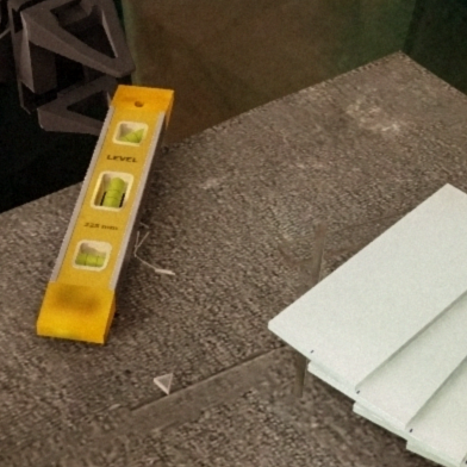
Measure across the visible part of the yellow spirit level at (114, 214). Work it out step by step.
Physical size: about 4.1 cm
Opposite edges: (76, 203), (139, 222)
Apparent size = sqrt((139 - 76)^2 + (222 - 203)^2) = 66 px
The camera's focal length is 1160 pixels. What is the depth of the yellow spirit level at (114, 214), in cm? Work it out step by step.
Depth = focal length * physical size / apparent size = 1160 * 4.1 / 66 = 72.1 cm
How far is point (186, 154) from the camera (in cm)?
78.2
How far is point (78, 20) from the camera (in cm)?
82.3
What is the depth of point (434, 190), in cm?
75.3
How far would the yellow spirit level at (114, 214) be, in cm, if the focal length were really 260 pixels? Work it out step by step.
Depth = focal length * physical size / apparent size = 260 * 4.1 / 66 = 16.2 cm
